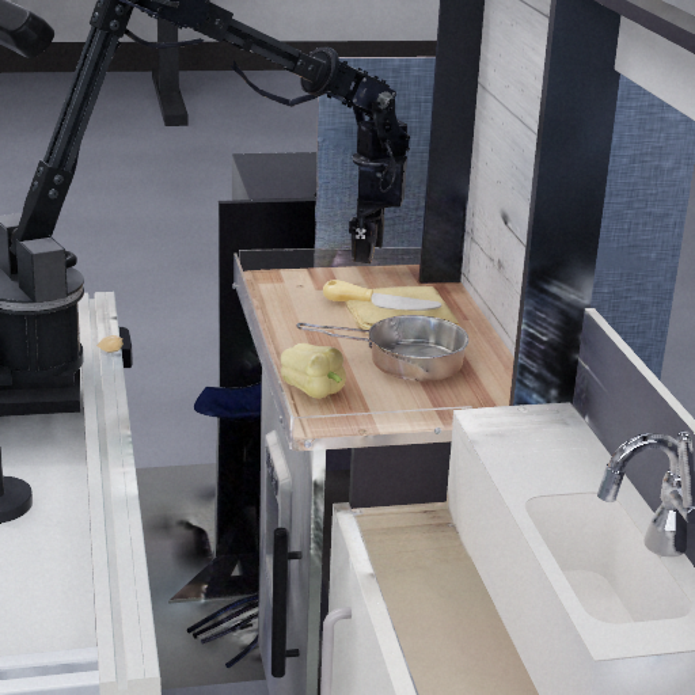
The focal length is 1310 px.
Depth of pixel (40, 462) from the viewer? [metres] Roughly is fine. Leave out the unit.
1.2

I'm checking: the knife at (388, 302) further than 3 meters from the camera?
Nope.

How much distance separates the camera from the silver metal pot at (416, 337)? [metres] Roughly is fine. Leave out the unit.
1.4

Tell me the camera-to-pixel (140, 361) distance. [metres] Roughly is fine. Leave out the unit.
2.5

